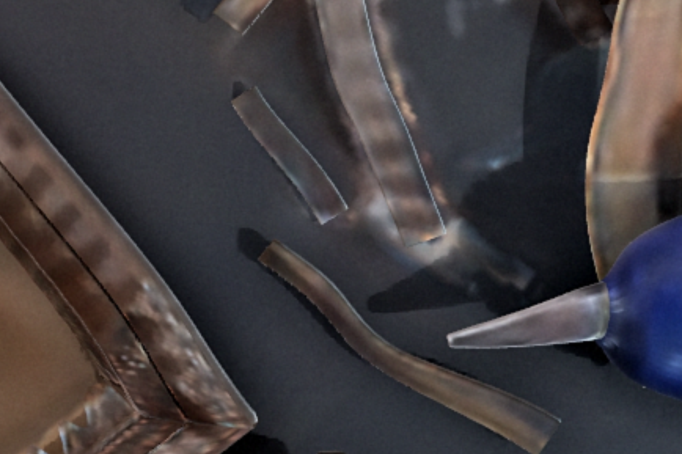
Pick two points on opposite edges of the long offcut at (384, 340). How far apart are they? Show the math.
Actual size ~ 4.7 cm
Endpoints: (260, 262), (546, 442)
Size in the image = sqrt((546 - 260)**2 + (442 - 262)**2) = 338 px
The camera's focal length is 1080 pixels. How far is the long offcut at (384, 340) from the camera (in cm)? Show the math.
Distance from the camera = focal length * actual size / size in the image = 1080 * 4.7 / 338 = 15.0 cm
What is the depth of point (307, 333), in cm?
15.5
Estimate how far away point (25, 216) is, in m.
0.144
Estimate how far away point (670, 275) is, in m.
0.136
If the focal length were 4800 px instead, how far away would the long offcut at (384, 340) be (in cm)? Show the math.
Distance from the camera = focal length * actual size / size in the image = 4800 * 4.7 / 338 = 66.7 cm
